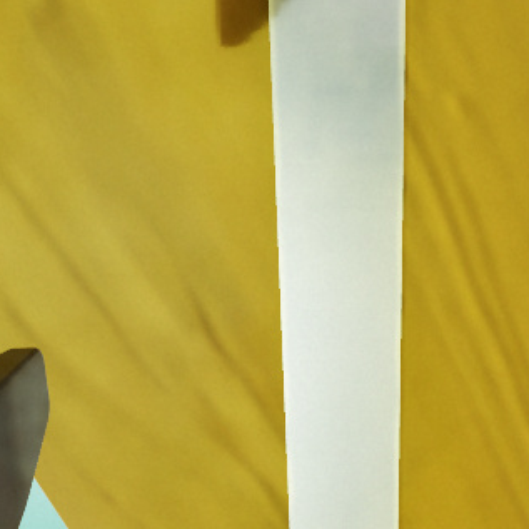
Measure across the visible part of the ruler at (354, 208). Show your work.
Actual span ≈ 2.6 cm
Opposite edges: (277, 208), (402, 208)
Apparent span = 402 − 277 = 125 px
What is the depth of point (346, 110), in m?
0.158
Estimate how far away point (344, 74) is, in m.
0.155
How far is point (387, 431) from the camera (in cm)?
18.2
